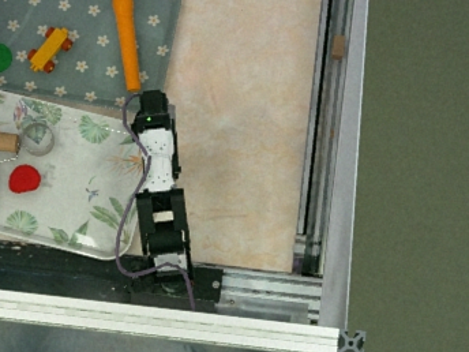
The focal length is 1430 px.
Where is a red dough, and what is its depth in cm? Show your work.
Location: (19, 183)
Edges: (9, 178), (40, 178)
Apparent size = 40 - 9 = 31 px
Real size: about 6.7 cm
Depth = focal length * real size / apparent size = 1430 * 6.7 / 31 = 309.1 cm
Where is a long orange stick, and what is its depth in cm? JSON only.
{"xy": [132, 72], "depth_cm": 314.4}
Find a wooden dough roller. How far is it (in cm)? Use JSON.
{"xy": [0, 142], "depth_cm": 310.6}
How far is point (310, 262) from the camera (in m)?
3.139
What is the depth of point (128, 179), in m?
3.126
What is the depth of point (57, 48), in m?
3.161
